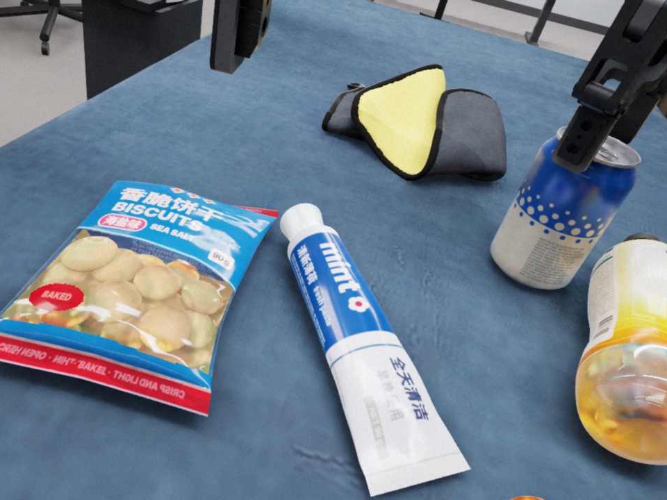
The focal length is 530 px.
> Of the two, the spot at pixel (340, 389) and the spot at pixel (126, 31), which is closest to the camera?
spot at pixel (340, 389)
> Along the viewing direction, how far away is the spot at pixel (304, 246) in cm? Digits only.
34.3
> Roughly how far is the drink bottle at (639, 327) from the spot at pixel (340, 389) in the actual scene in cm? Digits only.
17.2
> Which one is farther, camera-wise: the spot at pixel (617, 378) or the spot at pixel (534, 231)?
spot at pixel (534, 231)
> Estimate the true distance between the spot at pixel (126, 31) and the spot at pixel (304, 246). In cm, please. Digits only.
65.9
